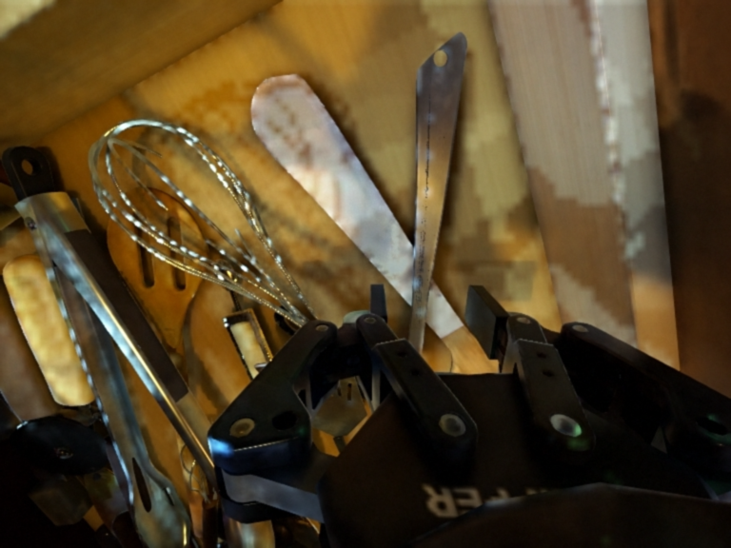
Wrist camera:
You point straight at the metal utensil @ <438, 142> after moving 0.7cm to the right and 8.1cm up.
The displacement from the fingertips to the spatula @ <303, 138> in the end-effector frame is 6.5cm to the left, 8.3cm up and 2.7cm forward.
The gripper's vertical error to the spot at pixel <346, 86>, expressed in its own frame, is 10.8cm up.
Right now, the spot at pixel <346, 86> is 11.9cm from the gripper tips.
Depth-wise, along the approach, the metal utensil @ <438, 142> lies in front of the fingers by 2.7cm.
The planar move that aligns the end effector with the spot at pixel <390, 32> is 2.0cm to the left and 13.0cm up.
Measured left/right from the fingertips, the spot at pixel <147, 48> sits 12.9cm to the left.
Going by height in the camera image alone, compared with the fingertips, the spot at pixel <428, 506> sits lower.
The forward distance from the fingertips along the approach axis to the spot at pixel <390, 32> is 3.0cm.
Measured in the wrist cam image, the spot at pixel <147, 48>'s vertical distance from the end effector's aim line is 11.8cm up.
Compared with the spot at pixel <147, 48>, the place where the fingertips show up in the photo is lower.
